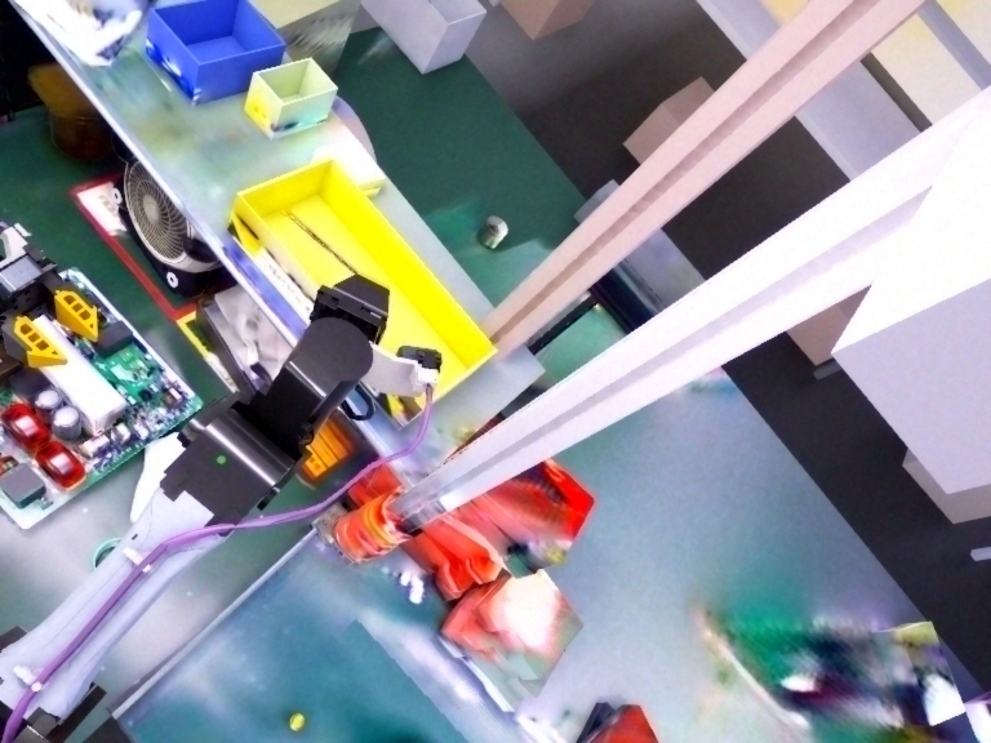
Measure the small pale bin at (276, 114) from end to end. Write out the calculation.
Real span ≈ 12.2 cm
Edge pixels: (245, 112), (334, 82)
Span in pixels = √((334 − 245)² + (112 − 82)²) = 94 px
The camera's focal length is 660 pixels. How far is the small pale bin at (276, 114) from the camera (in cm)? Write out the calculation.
Depth = focal length × real span ÷ span in pixels = 660 × 12.2 ÷ 94 = 85.7 cm
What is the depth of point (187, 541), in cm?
47.9
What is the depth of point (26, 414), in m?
0.852
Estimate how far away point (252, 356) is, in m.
1.052
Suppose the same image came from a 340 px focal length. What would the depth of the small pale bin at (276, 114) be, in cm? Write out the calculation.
Depth = focal length × real span ÷ span in pixels = 340 × 12.2 ÷ 94 = 44.1 cm
